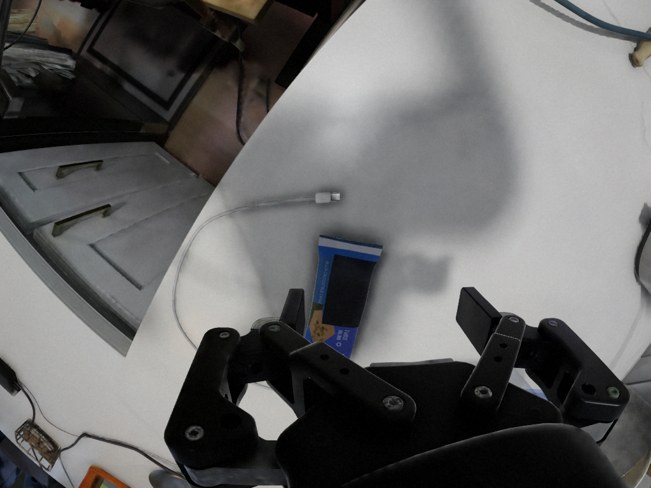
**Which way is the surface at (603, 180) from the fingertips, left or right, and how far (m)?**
right 0.253 m

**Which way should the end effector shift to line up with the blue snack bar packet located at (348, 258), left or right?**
left

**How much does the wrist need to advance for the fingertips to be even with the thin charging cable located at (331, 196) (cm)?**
7.7 cm

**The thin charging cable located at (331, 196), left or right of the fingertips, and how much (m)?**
left 0.028 m

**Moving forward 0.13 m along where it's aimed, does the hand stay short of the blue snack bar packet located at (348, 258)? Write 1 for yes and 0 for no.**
0

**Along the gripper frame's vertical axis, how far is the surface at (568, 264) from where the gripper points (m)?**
down 0.014 m

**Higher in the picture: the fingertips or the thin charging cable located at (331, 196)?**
the thin charging cable located at (331, 196)

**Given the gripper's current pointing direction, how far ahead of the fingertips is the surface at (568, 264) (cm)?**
8.3 cm

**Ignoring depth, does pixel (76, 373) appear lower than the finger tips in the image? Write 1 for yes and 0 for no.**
1

